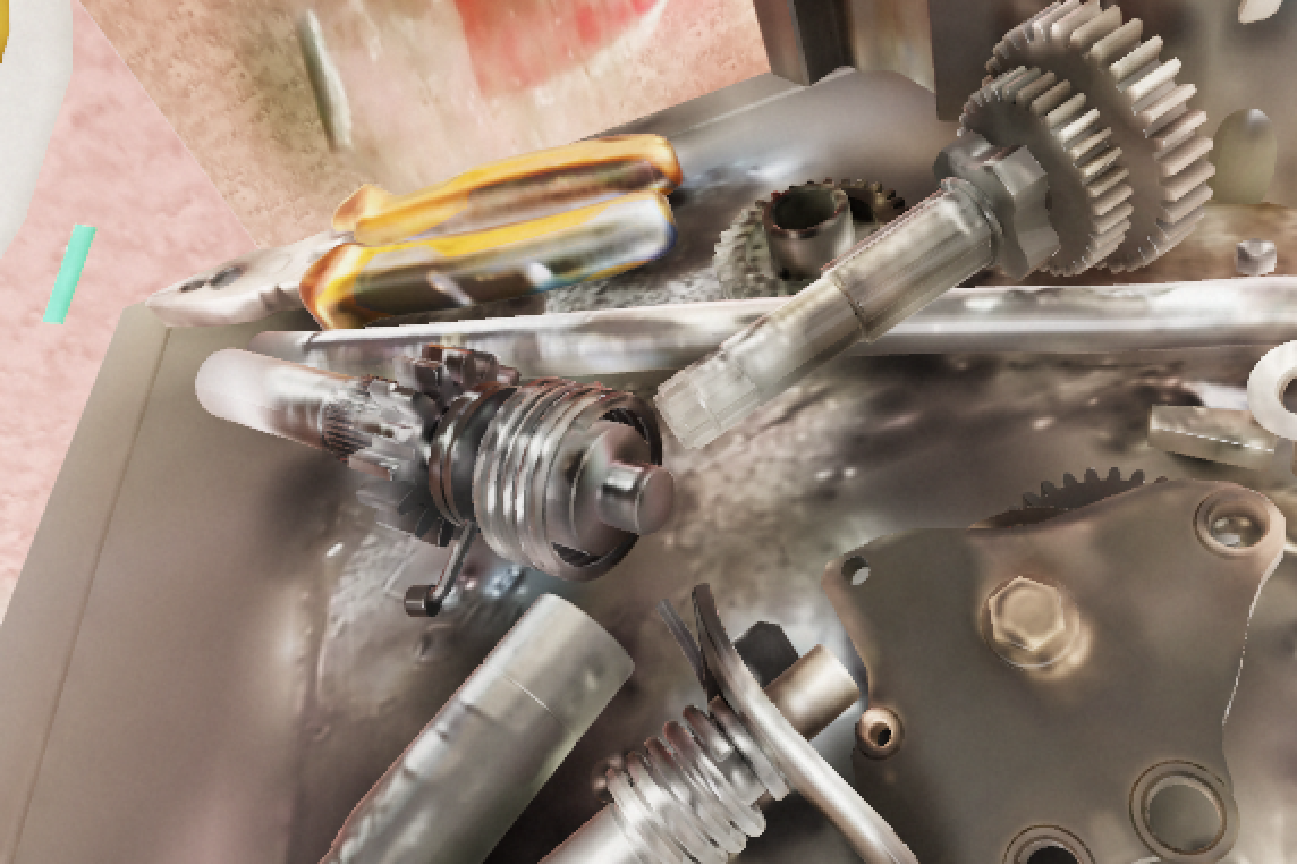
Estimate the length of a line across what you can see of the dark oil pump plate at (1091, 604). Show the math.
True size: about 5.6 cm
Edges: (852, 749), (1237, 683)
Size in pixels = sqrt((1237 - 852)^2 + (749 - 683)^2) = 391 px
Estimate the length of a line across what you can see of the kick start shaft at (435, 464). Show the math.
True size: about 6.2 cm
Edges: (432, 342), (440, 607)
Size in pixels = sqrt((440 - 432)^2 + (607 - 342)^2) = 265 px
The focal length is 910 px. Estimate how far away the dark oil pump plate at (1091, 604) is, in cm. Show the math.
Distance from the camera = focal length * true size / size in pixels = 910 * 5.6 / 391 = 13.0 cm
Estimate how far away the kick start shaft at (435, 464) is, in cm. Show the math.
Distance from the camera = focal length * true size / size in pixels = 910 * 6.2 / 265 = 21.3 cm
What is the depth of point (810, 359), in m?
0.199
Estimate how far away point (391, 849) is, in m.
0.152
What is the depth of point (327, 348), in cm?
26.5
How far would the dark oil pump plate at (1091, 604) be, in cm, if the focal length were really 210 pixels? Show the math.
Distance from the camera = focal length * true size / size in pixels = 210 * 5.6 / 391 = 3.0 cm
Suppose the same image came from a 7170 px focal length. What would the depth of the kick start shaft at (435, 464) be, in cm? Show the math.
Distance from the camera = focal length * true size / size in pixels = 7170 * 6.2 / 265 = 167.8 cm
